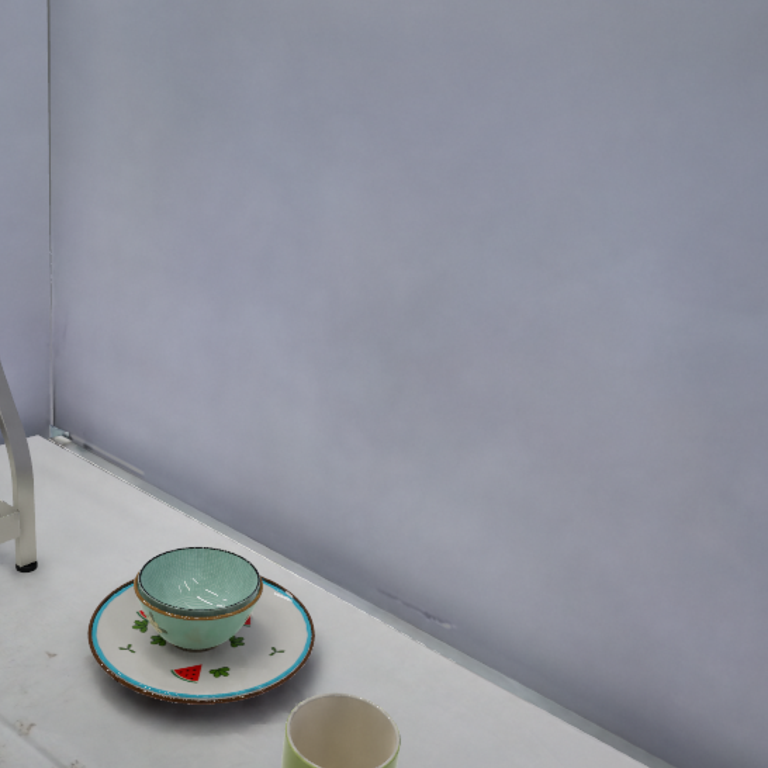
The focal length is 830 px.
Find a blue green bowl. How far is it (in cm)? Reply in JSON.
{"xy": [189, 585], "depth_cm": 82.8}
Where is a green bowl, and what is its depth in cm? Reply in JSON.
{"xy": [184, 632], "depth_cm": 74.0}
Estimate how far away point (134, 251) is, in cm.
110.4
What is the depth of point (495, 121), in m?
0.744
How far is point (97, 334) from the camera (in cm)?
119.3
